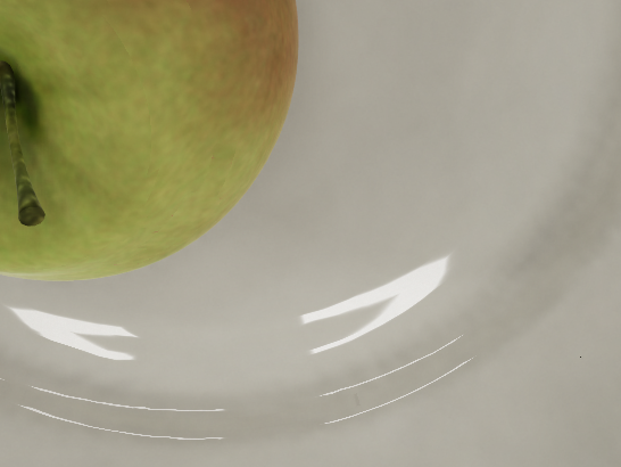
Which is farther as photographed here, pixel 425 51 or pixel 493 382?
pixel 493 382

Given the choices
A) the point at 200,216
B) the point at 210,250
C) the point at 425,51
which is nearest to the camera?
the point at 200,216

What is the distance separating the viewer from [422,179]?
0.198m

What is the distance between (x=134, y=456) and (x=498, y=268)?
89 mm

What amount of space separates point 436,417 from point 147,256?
0.326ft

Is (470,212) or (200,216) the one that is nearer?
(200,216)

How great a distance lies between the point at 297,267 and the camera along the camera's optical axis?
20.9 centimetres

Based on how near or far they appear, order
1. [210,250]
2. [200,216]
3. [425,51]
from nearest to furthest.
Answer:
[200,216]
[425,51]
[210,250]

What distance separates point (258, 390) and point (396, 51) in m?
0.083

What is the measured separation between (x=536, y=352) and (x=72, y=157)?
118 mm

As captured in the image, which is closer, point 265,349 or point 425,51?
point 425,51

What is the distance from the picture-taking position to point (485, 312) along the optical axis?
8.37 inches

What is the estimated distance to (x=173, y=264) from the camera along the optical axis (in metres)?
0.210

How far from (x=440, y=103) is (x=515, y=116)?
0.047ft

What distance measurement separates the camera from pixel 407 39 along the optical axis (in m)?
0.184

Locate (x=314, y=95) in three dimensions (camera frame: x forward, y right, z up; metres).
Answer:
(0.190, 0.001, 0.025)

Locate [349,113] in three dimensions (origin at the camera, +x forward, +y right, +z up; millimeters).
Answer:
(192, 7, 22)

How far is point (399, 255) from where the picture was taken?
20.7 cm

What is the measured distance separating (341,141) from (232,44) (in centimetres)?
7.3

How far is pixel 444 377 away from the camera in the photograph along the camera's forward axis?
0.708ft

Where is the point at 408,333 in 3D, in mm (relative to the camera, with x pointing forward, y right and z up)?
(218, 21, -21)

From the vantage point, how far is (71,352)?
223mm

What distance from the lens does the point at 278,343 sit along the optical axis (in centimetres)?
22.0
